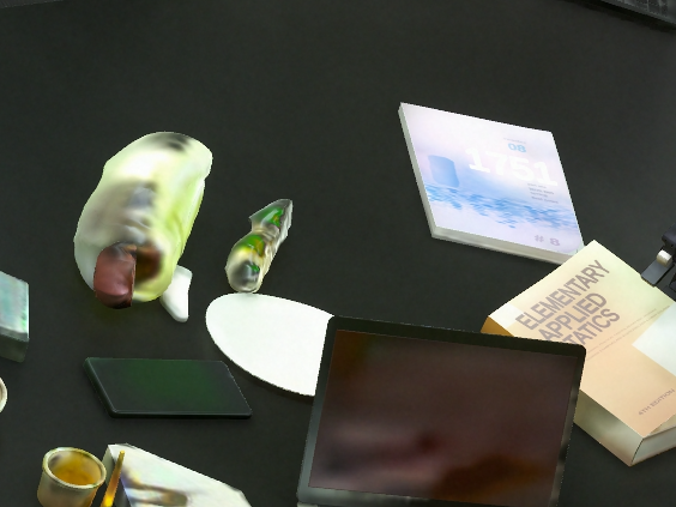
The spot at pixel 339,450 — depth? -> 11.9 feet
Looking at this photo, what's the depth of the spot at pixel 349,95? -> 14.5 feet
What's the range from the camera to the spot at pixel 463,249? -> 13.7 feet
